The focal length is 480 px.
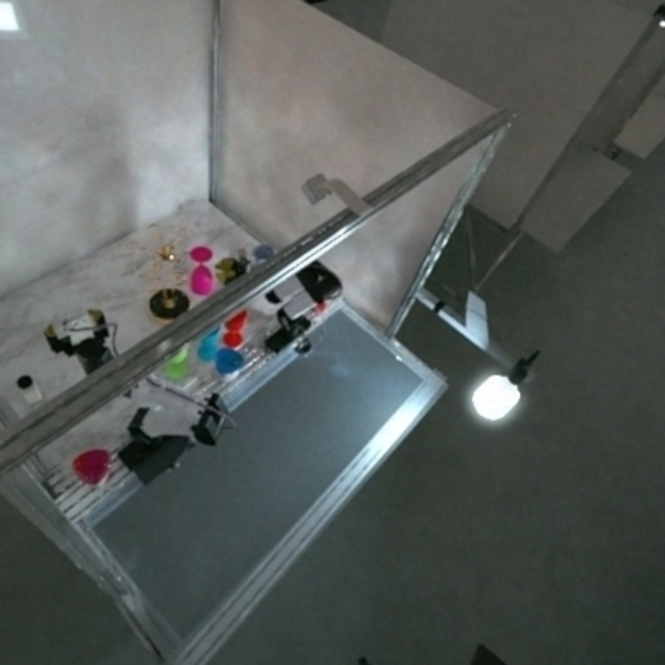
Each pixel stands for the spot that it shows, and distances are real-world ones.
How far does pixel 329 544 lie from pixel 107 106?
6.404 ft

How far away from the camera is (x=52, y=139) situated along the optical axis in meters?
1.402

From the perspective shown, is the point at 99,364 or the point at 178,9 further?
the point at 178,9

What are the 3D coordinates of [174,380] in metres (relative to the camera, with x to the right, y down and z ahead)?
(-0.540, 0.159, 1.618)

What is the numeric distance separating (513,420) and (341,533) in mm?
1188

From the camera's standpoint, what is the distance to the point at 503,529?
2416mm

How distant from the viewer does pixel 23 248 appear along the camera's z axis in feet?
5.186

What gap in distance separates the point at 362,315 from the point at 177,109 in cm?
105.7

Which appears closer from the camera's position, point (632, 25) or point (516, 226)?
point (632, 25)

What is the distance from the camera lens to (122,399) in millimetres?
1542

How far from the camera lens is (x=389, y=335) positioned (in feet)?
6.275

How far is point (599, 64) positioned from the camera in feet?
6.071

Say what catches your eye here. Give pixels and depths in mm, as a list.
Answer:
- pink wine glass (200,281): 1614 mm

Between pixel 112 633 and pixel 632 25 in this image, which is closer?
pixel 632 25

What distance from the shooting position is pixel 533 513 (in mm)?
2496

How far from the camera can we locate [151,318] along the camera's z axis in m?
1.735

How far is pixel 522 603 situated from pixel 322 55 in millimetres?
2354

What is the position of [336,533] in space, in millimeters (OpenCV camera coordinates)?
(14, 900, 2232)
